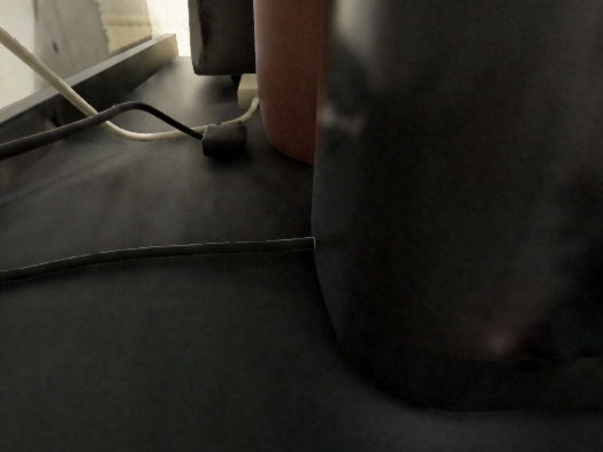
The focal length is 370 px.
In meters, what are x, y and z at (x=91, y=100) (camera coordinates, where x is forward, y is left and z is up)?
(0.372, 0.217, 0.129)

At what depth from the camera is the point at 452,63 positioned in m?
0.069

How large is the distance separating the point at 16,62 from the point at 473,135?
0.360m

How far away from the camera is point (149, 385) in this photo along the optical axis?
120mm

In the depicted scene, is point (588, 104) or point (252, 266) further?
point (252, 266)

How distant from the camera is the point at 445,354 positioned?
0.101 m

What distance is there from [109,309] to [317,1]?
198mm

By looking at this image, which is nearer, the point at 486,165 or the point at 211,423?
the point at 486,165

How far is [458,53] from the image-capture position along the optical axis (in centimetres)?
6.8

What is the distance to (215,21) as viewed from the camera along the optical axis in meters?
0.470

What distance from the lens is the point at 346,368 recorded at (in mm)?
129

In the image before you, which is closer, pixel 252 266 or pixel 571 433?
pixel 571 433

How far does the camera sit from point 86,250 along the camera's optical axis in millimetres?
183

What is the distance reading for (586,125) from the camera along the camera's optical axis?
0.221ft

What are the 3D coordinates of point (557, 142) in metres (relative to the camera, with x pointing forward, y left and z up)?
(0.069, -0.046, 0.015)

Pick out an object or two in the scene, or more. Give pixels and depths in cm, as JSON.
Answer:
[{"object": "black power cord", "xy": [233, 137], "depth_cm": 28.6}]

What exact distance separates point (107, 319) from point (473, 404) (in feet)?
0.435

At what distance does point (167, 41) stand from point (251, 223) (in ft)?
2.048
